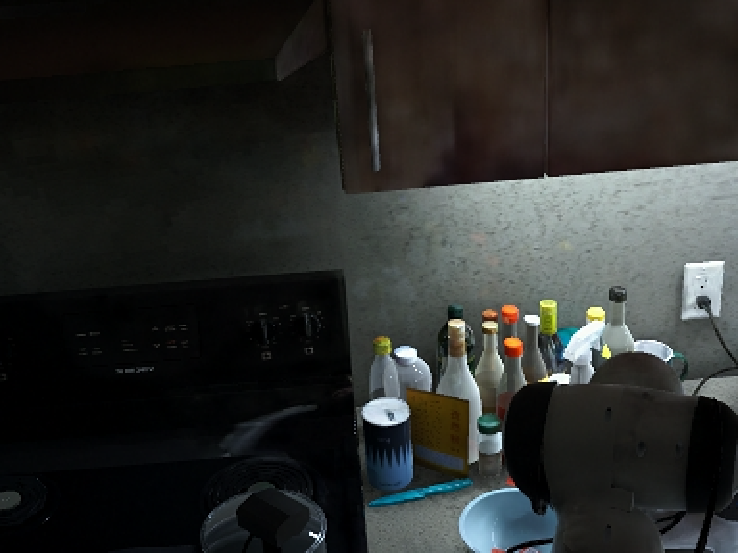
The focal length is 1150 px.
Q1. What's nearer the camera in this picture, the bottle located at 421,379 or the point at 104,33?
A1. point at 104,33

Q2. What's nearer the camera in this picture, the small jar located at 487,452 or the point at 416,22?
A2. point at 416,22

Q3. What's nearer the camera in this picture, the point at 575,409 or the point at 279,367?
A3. point at 575,409

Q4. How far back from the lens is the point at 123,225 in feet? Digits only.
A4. 6.7

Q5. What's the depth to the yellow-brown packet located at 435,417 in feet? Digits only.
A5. 6.5

